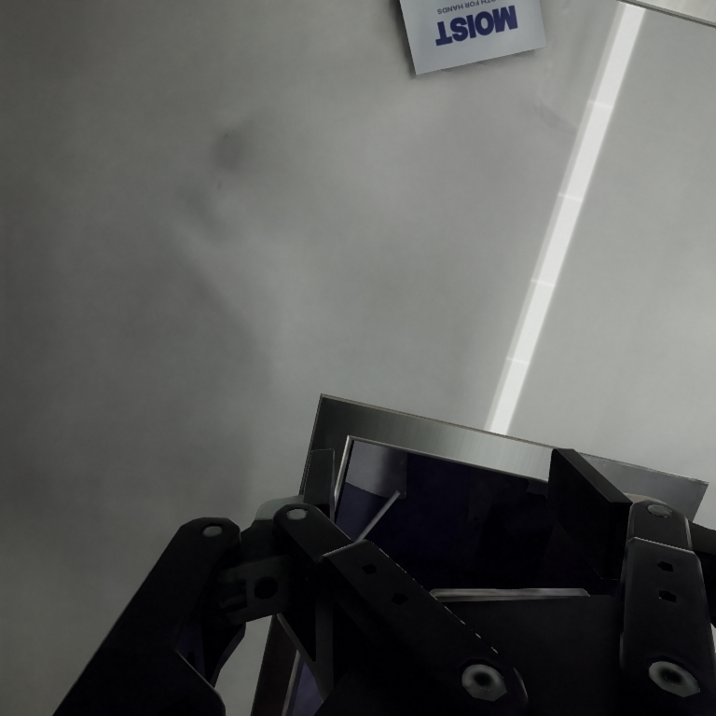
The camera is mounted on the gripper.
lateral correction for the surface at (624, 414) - Right.
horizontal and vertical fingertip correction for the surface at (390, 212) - 0.013 metres left and 0.090 metres up.
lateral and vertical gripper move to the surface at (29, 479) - 0.185 metres left and 0.034 metres down.
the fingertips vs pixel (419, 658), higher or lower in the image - Higher.
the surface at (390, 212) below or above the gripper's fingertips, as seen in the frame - Above.
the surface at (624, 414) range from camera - 0.220 metres.
